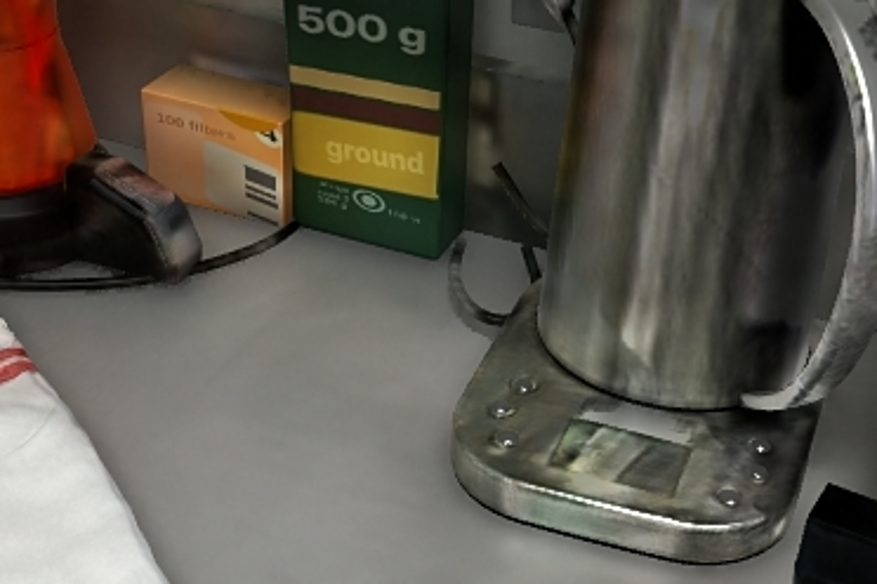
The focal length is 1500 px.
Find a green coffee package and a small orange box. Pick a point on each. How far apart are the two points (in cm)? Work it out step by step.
Green coffee package: at (413, 74), depth ≈ 81.4 cm
Small orange box: at (196, 111), depth ≈ 86.7 cm
Gap in the image plane ≈ 13.1 cm
Depth gap = 86.7 - 81.4 = 5.3 cm
Total distance = √(gap in the image plane² + depth gap²) = √(13.1² + 5.3²) = 14.1 cm
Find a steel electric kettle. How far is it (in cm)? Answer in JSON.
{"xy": [673, 286], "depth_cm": 69.5}
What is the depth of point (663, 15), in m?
0.63
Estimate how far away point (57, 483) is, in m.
0.67
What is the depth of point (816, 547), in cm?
45.1
